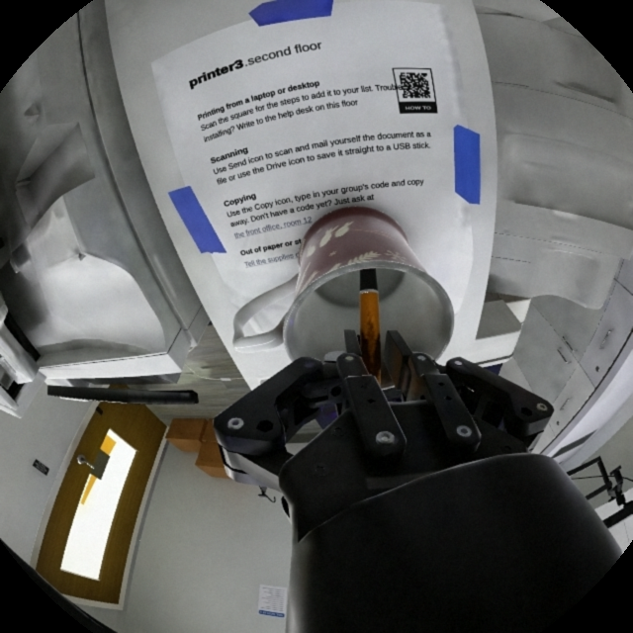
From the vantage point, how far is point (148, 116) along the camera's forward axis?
132 millimetres

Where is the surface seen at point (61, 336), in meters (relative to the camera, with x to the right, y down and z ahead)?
(-0.336, 0.027, 0.238)

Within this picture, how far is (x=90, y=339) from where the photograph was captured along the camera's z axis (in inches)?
9.14

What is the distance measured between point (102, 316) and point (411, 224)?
0.972 feet

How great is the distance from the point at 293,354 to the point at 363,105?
0.547 ft

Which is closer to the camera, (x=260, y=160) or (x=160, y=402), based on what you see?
(x=260, y=160)

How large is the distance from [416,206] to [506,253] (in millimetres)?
181

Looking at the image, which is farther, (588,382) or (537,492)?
(588,382)

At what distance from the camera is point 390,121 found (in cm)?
14.2

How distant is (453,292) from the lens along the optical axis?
224mm

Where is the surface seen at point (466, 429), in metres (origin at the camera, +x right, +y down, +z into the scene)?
(0.046, 0.035, 0.068)

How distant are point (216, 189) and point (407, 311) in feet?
0.551

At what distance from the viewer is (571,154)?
0.507ft

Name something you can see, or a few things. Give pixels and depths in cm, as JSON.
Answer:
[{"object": "white paper sheet", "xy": [248, 170], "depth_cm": 16.6}, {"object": "drawer", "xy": [613, 325], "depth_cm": 57.4}]

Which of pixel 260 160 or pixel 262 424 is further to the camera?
pixel 260 160

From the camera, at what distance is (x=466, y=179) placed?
0.530ft

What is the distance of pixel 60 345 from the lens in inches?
9.85

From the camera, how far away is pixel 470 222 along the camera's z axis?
0.183 meters
